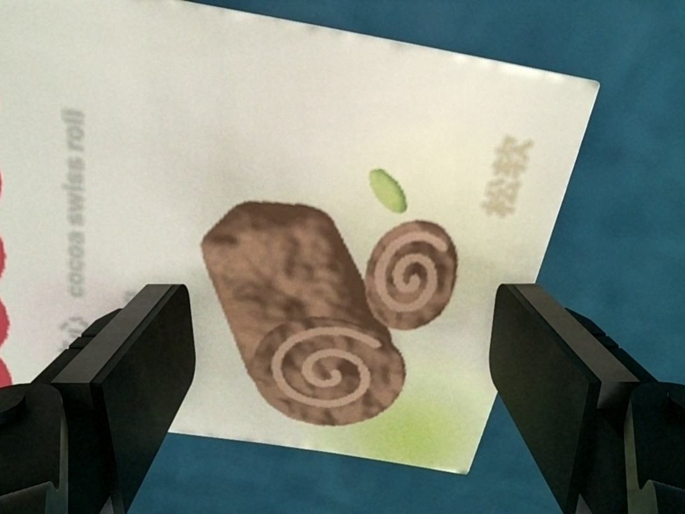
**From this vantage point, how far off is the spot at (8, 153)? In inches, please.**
Estimated at 4.1 inches.

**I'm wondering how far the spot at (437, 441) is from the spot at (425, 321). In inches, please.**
1.4 inches

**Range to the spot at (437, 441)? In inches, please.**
5.1 inches.

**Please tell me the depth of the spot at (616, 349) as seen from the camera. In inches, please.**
The camera is 3.2 inches from the spot at (616, 349).

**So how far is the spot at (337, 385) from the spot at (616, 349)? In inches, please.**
I get 2.6 inches.

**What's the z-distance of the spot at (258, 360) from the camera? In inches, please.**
About 4.8 inches.

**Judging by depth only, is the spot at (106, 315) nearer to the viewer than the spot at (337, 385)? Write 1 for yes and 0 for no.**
1

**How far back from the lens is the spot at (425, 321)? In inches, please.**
The spot at (425, 321) sits about 4.7 inches away.

